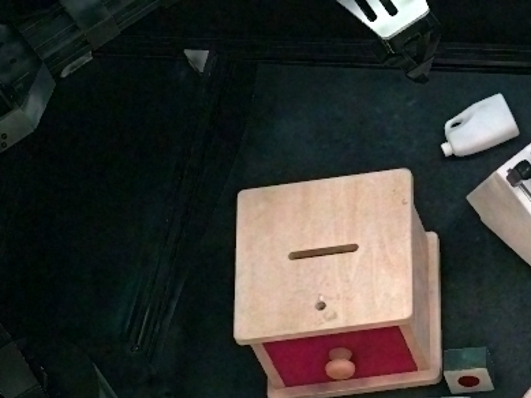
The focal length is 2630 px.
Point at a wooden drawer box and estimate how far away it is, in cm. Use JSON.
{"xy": [337, 271], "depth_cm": 214.7}
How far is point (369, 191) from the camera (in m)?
2.18
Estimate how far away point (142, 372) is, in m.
2.23
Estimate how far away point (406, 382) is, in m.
2.20
